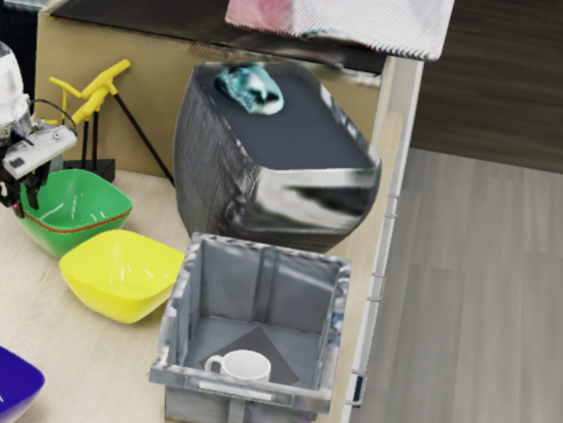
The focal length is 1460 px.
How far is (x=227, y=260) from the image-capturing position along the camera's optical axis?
2.544 m

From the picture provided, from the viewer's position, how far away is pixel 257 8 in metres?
2.947

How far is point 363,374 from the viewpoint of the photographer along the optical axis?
109.17 inches

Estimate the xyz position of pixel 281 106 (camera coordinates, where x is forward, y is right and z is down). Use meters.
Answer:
(2.770, 0.000, -0.199)

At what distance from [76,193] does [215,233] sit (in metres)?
0.345

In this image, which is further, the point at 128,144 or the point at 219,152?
the point at 128,144

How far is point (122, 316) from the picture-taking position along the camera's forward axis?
2550 millimetres

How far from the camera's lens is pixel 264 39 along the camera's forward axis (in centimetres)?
295.5

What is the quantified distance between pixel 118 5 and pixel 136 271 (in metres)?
0.634

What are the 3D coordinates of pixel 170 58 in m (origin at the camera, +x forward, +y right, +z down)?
(2.949, -0.224, -0.308)

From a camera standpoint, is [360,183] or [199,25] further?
[199,25]

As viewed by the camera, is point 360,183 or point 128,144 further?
point 128,144

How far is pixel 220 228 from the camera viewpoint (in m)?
2.648

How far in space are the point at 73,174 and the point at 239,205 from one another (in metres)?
0.441

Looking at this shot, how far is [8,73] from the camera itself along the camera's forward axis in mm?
2466

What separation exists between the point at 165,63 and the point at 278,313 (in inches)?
25.58

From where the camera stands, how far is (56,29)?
9.718ft
